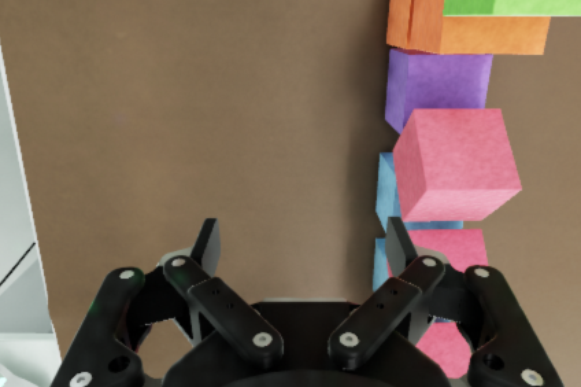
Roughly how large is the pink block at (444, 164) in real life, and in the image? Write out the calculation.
Physical size: about 8.6 cm
Edge pixels: (394, 164), (514, 164)
Apparent size = 514 - 394 = 120 px
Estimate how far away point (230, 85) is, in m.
0.365
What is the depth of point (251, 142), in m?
0.384
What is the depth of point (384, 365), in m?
0.121
